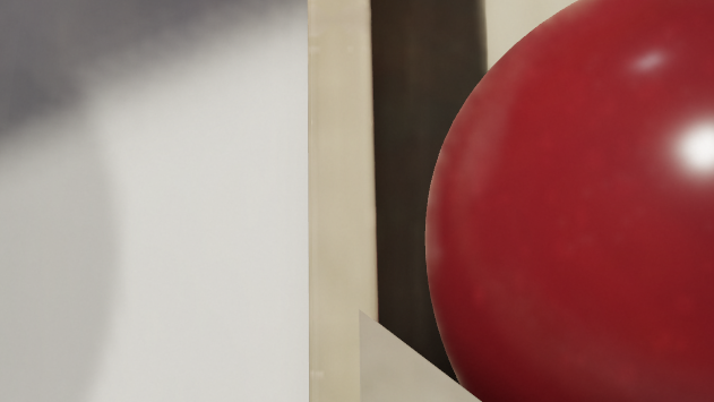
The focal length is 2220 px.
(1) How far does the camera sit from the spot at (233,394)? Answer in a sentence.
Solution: From where the picture was taken, the spot at (233,394) is about 0.340 metres away.
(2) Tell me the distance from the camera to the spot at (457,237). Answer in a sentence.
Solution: The camera depth at the spot at (457,237) is 0.288 metres.
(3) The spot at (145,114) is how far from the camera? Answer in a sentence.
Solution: The camera is separated from the spot at (145,114) by 0.370 metres.
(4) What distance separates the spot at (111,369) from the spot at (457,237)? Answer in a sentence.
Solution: The vector from the spot at (111,369) to the spot at (457,237) has a length of 0.077 metres.
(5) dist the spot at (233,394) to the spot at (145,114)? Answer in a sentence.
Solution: The distance separating the spot at (233,394) and the spot at (145,114) is roughly 0.055 metres.
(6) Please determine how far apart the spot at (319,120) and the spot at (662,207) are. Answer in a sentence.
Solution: The segment joining the spot at (319,120) and the spot at (662,207) has a length of 0.057 metres.
